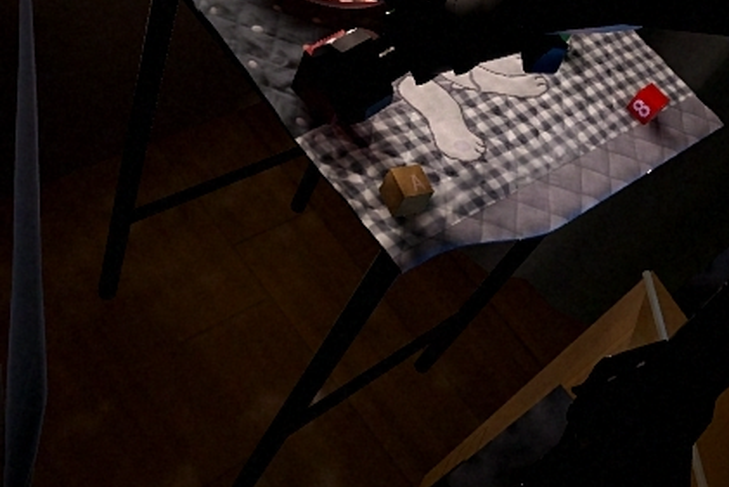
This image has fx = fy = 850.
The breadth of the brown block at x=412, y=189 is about 4 cm.
